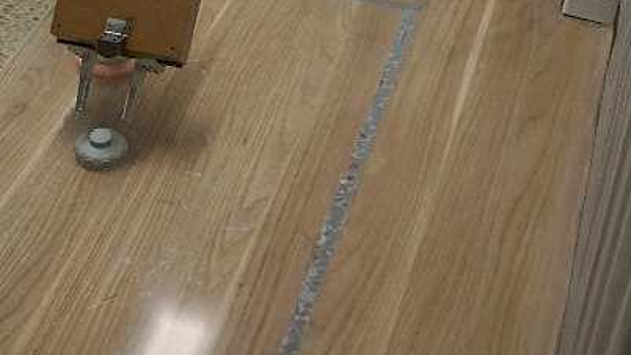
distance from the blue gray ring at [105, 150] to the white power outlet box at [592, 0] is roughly 0.72 m
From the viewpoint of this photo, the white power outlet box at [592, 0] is 1.80 m away.
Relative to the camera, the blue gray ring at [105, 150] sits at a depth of 1.50 m.
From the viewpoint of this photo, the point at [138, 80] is 1.49 m away.
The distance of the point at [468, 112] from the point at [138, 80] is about 0.43 m.
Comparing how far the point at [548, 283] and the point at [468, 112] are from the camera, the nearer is the point at [548, 283].
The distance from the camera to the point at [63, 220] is 1.44 m.
